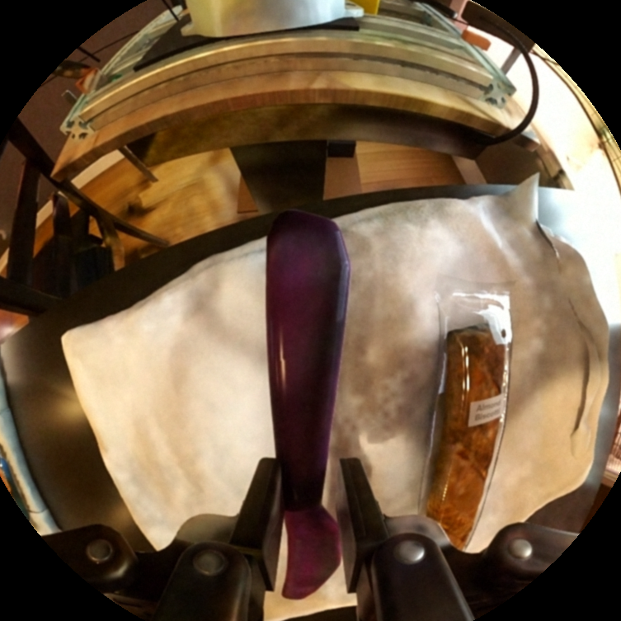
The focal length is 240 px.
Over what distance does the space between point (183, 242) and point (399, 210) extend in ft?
0.382

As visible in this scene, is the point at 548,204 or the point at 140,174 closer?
the point at 548,204

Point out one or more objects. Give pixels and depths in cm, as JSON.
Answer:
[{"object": "purple knife", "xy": [323, 258], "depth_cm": 6.1}]

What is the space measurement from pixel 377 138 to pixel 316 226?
0.703 feet

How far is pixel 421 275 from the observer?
3.65 inches

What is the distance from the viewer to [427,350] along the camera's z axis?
88 millimetres

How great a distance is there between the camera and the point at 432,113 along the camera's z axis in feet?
0.501

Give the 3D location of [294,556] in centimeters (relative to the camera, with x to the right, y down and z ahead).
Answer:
(-0.6, 9.7, 6.0)

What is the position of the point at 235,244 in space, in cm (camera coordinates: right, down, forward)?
(-3.9, -3.4, 11.8)

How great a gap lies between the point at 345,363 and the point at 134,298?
0.123 m

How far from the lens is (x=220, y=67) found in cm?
12.9

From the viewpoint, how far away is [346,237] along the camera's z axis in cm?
10.4

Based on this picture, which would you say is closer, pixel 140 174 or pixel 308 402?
pixel 308 402

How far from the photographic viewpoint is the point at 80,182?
894 millimetres

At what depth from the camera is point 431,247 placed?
9.8 centimetres

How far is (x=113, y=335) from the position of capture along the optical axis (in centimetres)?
10.1

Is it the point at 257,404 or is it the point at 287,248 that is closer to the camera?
the point at 287,248

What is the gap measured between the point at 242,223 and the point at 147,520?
0.643 ft
